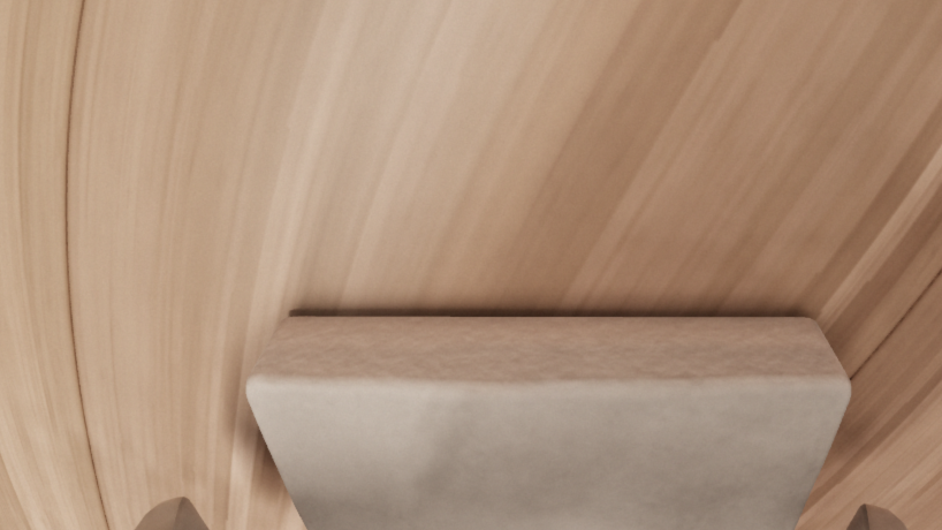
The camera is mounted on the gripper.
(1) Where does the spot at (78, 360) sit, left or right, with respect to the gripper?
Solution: left
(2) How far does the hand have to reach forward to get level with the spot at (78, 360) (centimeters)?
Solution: 1.1
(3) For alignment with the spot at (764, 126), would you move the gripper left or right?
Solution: right
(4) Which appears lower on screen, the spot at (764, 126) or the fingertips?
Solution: the fingertips
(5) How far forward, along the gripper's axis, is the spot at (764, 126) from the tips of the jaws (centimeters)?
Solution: 1.2
